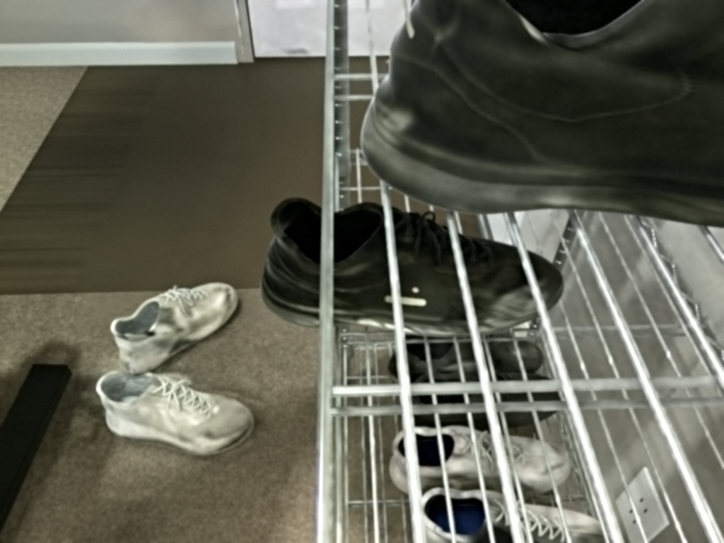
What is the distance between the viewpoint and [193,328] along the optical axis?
1.253 metres

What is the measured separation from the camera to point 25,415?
1049 mm

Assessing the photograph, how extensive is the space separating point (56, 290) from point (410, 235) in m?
1.179

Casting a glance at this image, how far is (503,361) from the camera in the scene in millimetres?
1034

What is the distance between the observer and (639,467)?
77.8cm

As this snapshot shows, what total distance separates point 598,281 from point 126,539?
1.024 metres

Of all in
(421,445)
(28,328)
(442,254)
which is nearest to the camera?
(442,254)

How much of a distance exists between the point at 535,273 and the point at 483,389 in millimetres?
385

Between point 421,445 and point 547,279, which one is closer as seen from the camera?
point 547,279

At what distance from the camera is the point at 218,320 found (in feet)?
4.222

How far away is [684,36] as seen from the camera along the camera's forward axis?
8.32 inches

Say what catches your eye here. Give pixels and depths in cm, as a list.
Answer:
- wire rack (334, 166): 77.5 cm
- grey white sneaker (138, 336): 114.3 cm

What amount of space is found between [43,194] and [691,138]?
1777 millimetres

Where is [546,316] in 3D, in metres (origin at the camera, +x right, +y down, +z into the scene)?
(0.076, 0.018, 0.231)

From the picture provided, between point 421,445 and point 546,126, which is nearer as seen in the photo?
point 546,126

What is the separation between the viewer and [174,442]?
1.083 metres

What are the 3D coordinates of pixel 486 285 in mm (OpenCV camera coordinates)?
(121, 13, 549)

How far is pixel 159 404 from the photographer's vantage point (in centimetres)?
103.5
